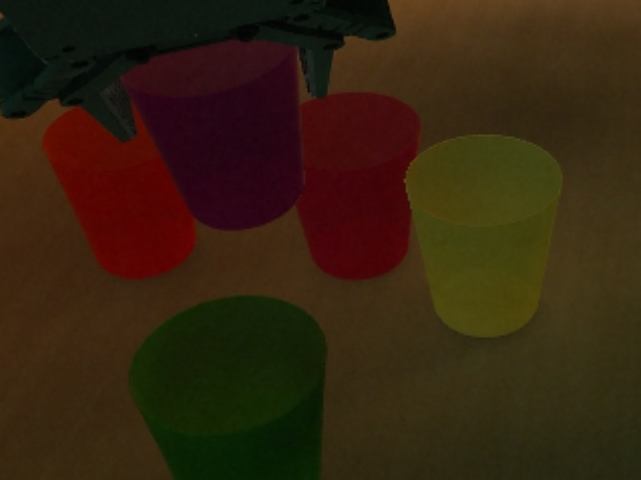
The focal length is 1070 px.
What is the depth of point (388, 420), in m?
0.505
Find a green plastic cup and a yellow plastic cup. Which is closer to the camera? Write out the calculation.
Green plastic cup: pixel (232, 362), depth ≈ 47.0 cm
Yellow plastic cup: pixel (487, 292), depth ≈ 52.4 cm
Compare the depths: 47.0 < 52.4
Closer: green plastic cup
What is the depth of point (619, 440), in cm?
49.2
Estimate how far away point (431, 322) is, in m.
0.561
